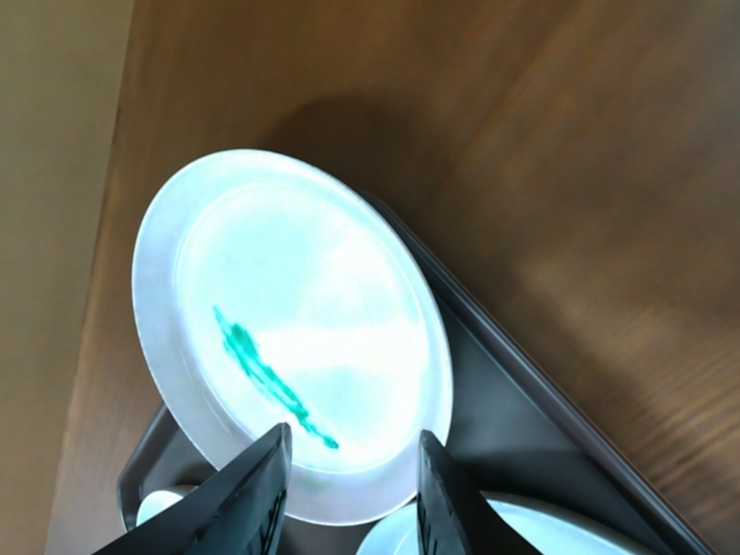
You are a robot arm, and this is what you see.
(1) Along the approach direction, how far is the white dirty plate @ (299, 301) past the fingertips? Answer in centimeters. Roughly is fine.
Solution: 8 centimeters or so.
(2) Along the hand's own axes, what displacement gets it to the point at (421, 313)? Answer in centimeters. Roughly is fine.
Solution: The fingertips will meet the point at (421, 313) after a gripper-frame move of 2 centimeters right, 1 centimeter up and 6 centimeters forward.
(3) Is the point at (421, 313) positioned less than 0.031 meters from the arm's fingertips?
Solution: no
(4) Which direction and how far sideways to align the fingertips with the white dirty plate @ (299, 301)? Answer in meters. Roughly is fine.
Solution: 0.03 meters left to line up with the white dirty plate @ (299, 301).
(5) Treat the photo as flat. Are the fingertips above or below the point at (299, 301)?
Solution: The fingertips appear below the point at (299, 301) in the photo.
